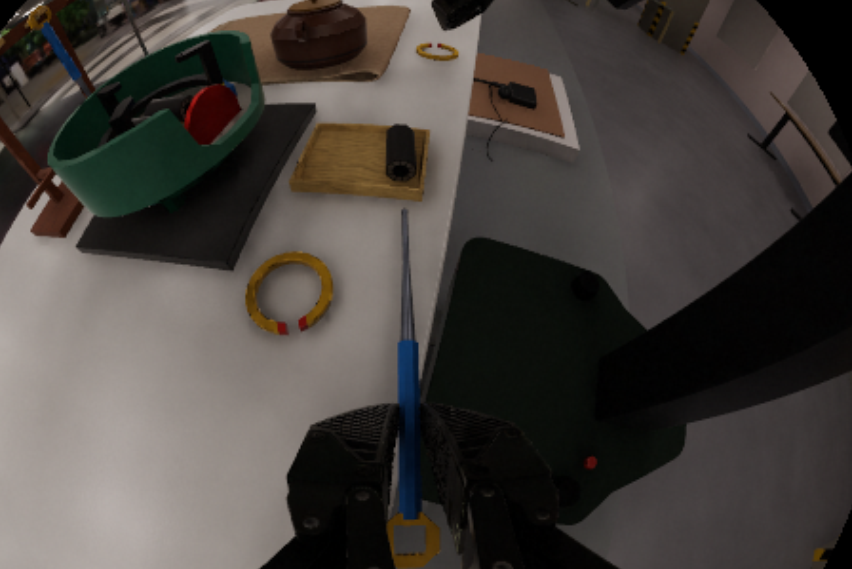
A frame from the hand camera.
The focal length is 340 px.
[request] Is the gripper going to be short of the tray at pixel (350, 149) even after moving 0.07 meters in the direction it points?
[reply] Yes.
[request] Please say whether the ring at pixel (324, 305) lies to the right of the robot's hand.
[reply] No.
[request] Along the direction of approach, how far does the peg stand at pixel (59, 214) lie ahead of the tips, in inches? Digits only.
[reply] 3.9
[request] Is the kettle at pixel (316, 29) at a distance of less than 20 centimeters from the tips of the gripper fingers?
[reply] No.
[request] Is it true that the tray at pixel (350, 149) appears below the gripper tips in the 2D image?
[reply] No.
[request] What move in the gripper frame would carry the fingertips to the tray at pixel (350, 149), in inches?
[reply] 1.6 left; 6.8 up; 4.8 forward
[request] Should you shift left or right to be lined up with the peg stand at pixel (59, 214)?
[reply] left
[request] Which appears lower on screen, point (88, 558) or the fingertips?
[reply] Point (88, 558).
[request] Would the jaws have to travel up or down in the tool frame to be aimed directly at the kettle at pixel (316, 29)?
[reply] up
